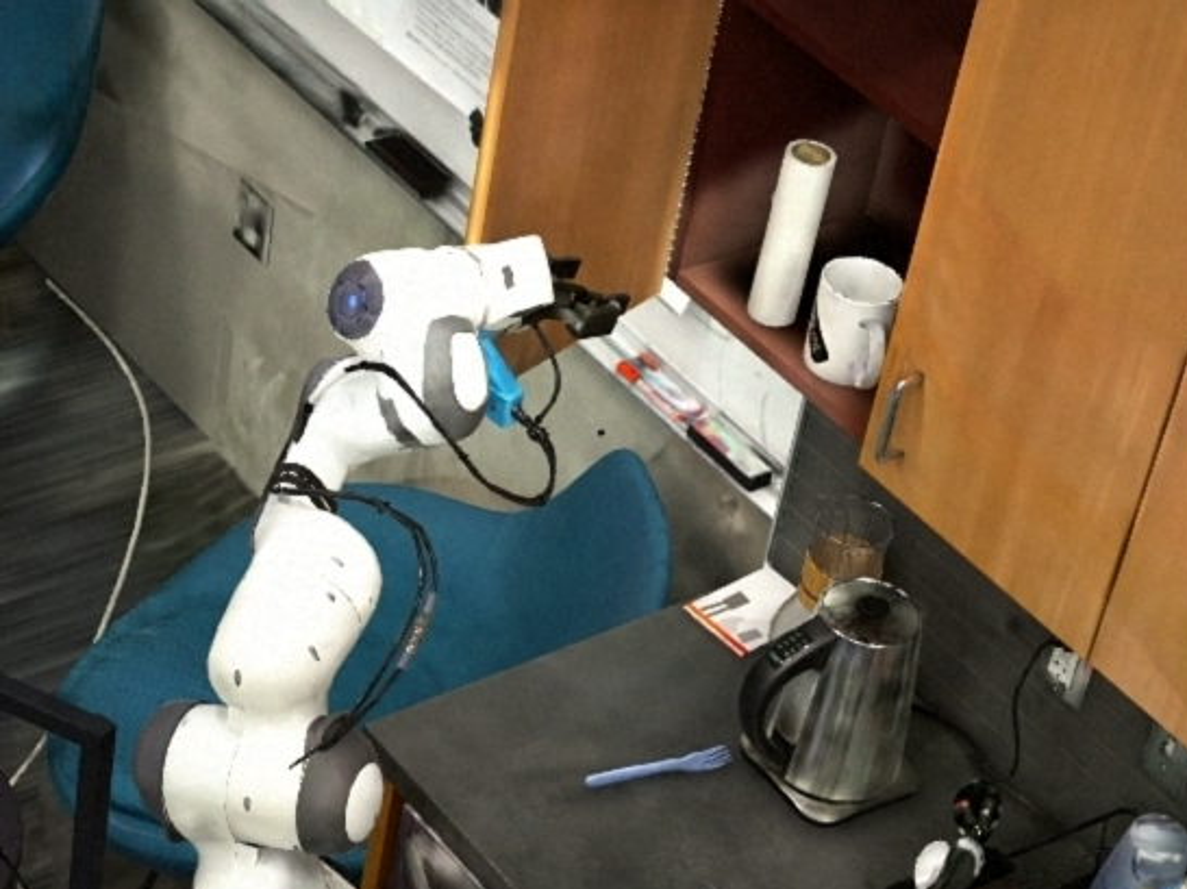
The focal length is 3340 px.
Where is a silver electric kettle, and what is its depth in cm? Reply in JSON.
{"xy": [853, 746], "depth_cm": 366.9}
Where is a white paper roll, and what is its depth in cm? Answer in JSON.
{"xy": [794, 220], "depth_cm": 343.3}
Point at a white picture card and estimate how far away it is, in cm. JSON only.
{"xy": [742, 633], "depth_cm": 393.9}
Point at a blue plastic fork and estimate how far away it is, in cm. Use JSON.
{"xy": [655, 768], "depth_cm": 372.7}
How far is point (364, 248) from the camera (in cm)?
490.8
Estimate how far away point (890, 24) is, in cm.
333.5
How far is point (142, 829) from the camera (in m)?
4.182
